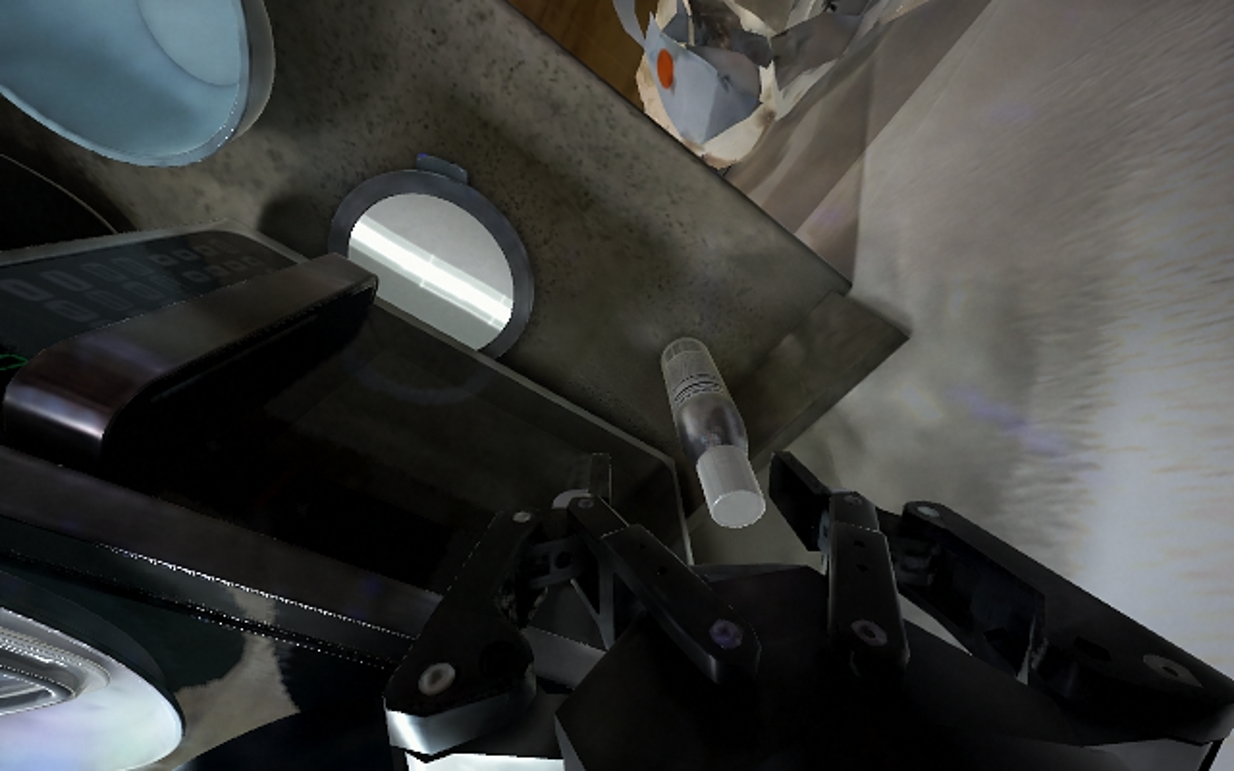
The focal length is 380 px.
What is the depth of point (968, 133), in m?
0.348
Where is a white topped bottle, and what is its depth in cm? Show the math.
Pixel: (687, 382)
Opposite edges: (671, 408), (728, 393)
Span in the image = √((728 − 671)² + (408 − 393)²) = 59 px
Physical span ≈ 4.9 cm
Distance from the camera = focal length × physical span / span in the image = 380 × 4.9 / 59 = 31.6 cm
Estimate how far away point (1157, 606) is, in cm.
14.7
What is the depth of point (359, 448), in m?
0.228
